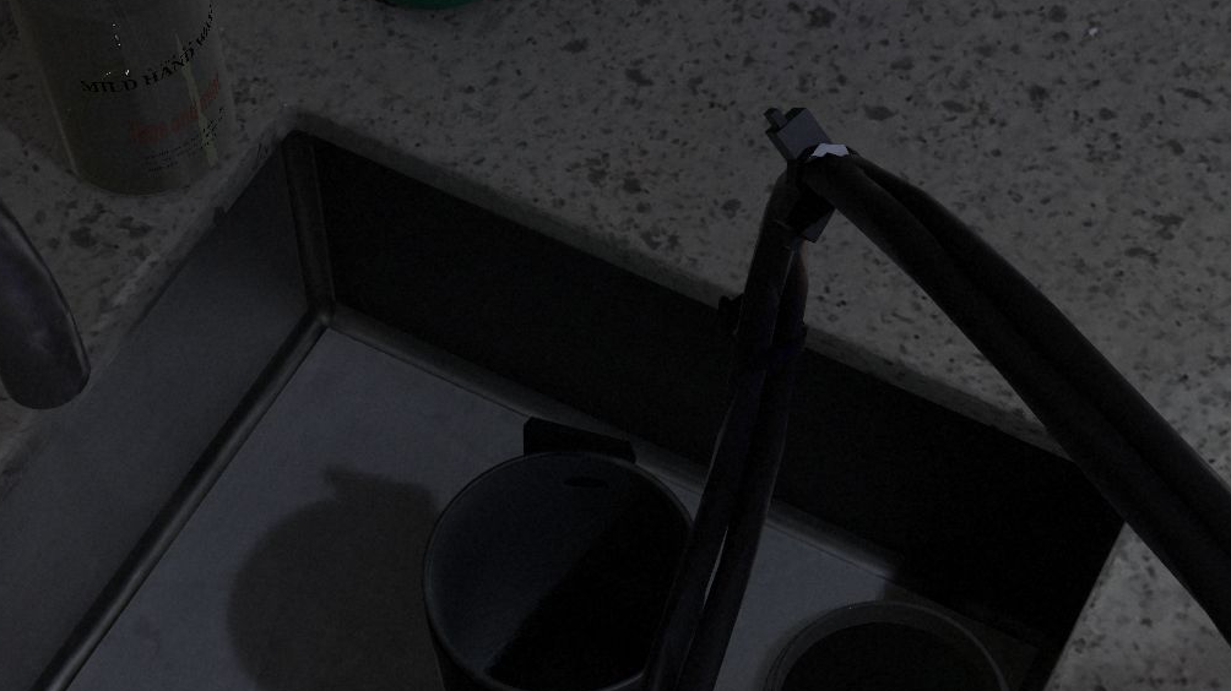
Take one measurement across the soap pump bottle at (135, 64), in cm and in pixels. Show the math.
True size ≈ 7.3 cm
Endpoints: (38, 87), (220, 45)
Size in the image = √((220 − 38)² + (87 − 45)²) = 187 px
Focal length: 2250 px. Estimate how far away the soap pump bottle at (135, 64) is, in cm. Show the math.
Distance = focal length × true size / size in the image = 2250 × 7.3 / 187 = 87.8 cm
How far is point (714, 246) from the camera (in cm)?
91.7
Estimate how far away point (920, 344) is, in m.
0.894
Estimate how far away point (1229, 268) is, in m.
0.912
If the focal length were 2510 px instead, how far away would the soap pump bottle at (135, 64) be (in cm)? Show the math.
Distance = focal length × true size / size in the image = 2510 × 7.3 / 187 = 98.0 cm
